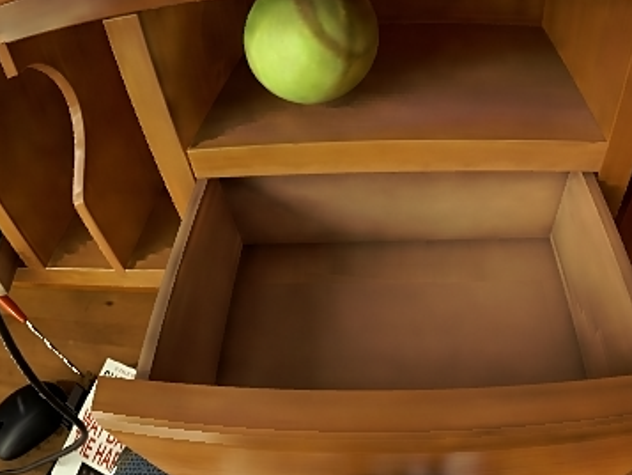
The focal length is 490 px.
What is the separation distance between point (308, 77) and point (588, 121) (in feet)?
0.428

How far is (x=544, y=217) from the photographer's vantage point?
24.5cm

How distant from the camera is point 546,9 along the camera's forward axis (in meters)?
0.265

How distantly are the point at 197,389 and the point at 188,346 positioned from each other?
0.180 ft

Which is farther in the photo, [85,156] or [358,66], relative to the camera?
[85,156]

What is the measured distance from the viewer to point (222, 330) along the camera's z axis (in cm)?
24.6

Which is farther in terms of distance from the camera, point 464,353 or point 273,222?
point 273,222

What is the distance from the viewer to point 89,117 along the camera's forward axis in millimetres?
259

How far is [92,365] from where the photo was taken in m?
0.443

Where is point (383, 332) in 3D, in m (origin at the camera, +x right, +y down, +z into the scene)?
(0.032, 0.046, 0.235)

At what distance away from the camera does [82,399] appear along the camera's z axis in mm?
398

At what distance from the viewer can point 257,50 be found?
20.0 cm

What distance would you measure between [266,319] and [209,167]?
82 millimetres

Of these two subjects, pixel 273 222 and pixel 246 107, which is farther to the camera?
pixel 273 222

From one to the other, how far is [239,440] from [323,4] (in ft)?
0.540

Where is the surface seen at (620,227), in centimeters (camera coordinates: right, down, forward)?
(28.5, -0.9, 39.9)

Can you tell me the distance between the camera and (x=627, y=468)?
15.3cm
